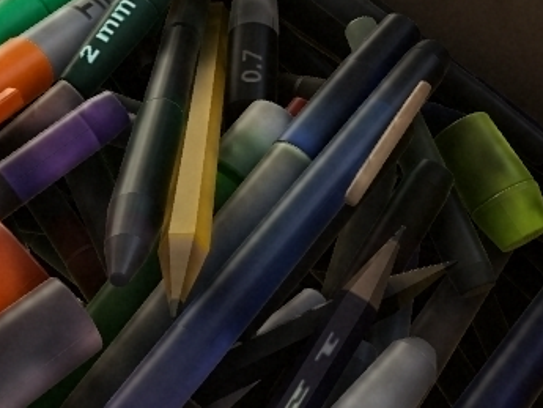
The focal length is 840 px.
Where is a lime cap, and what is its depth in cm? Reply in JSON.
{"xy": [506, 202], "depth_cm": 15.7}
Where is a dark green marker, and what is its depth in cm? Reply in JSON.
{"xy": [145, 2], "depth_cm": 17.6}
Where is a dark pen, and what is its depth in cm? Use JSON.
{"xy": [169, 76], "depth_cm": 16.9}
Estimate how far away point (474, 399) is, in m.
0.133
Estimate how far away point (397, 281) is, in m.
0.145
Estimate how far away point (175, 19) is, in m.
0.191
